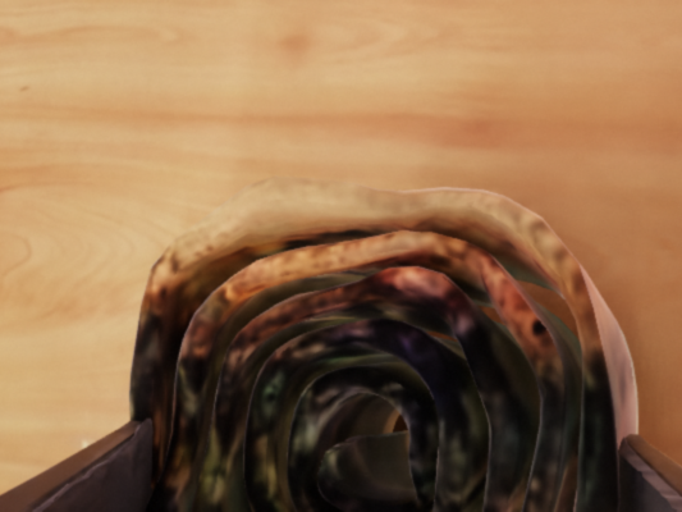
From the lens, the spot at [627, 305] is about 193 millimetres away.
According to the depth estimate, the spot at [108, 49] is 255 millimetres from the camera.
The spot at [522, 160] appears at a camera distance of 206 millimetres.
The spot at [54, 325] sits 248 millimetres from the camera.
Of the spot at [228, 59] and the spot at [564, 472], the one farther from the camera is the spot at [228, 59].
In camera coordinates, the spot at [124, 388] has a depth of 237 millimetres.
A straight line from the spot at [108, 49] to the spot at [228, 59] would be 38 millimetres long.
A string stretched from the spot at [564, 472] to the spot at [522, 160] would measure 89 millimetres.
